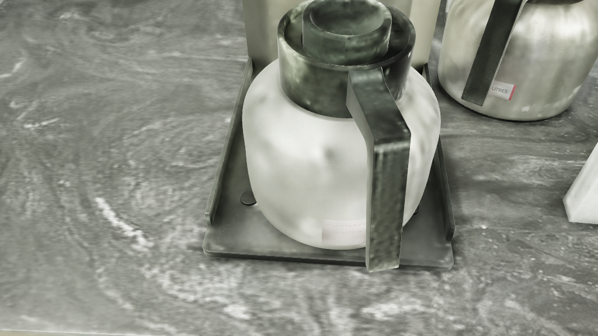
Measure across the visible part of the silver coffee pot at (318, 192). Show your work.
True size ≈ 15.4 cm
Opposite edges: (246, 94), (433, 156)
Size in pixels = √((433 - 246)² + (156 - 94)²) = 197 px
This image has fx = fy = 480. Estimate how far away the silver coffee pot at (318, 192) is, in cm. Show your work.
Depth = focal length × true size / size in pixels = 480 × 15.4 / 197 = 37.5 cm
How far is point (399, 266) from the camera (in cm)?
39.9
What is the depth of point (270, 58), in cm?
54.1
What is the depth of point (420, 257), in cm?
40.2
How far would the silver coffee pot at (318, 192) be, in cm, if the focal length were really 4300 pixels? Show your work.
Depth = focal length × true size / size in pixels = 4300 × 15.4 / 197 = 336.1 cm
